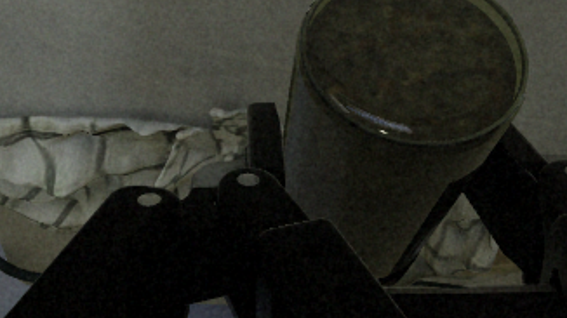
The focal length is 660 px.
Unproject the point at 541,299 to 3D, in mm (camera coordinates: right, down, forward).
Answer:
(37, 20, 101)

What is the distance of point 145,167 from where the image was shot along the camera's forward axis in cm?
36.3

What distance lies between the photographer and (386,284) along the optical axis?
7.46 inches

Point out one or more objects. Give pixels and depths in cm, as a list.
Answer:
- glass container [380, 53]: 12.2 cm

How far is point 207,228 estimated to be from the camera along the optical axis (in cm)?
12.0

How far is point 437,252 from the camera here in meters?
0.456

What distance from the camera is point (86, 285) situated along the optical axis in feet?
0.316

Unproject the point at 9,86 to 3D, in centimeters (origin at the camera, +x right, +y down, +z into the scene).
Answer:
(-12.7, -3.4, 29.6)

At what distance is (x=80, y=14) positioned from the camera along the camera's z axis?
25.3 centimetres

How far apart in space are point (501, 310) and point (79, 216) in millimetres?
362

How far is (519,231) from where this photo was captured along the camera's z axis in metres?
0.138

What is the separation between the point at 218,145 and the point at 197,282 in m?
0.223

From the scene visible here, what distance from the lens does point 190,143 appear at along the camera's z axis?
0.341 metres
